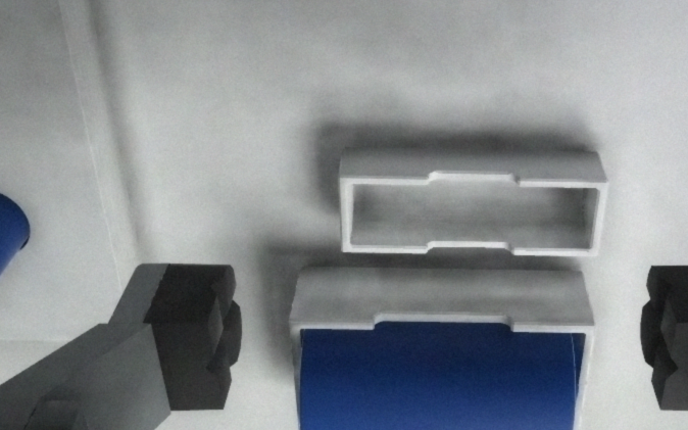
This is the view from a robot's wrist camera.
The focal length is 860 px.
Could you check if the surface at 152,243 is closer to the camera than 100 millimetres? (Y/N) N
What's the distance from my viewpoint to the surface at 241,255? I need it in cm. 20.3
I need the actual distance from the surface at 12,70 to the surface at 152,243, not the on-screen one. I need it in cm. 5.2
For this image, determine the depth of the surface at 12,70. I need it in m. 0.167
